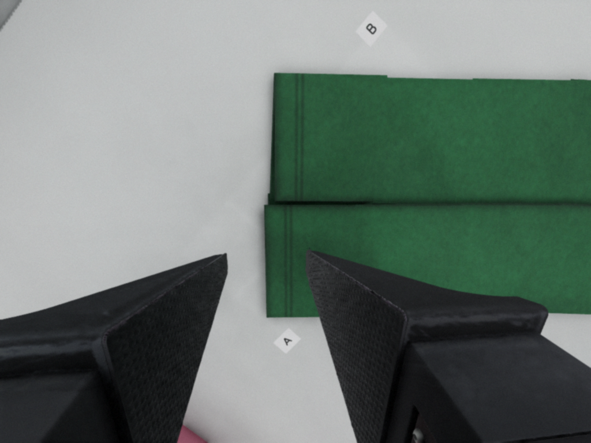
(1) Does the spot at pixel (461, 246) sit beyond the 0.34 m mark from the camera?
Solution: no
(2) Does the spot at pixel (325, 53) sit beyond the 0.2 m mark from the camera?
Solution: no
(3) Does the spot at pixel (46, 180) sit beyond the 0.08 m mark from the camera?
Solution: yes
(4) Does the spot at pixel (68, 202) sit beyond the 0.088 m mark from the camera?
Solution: yes
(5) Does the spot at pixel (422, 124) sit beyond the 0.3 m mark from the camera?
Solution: no
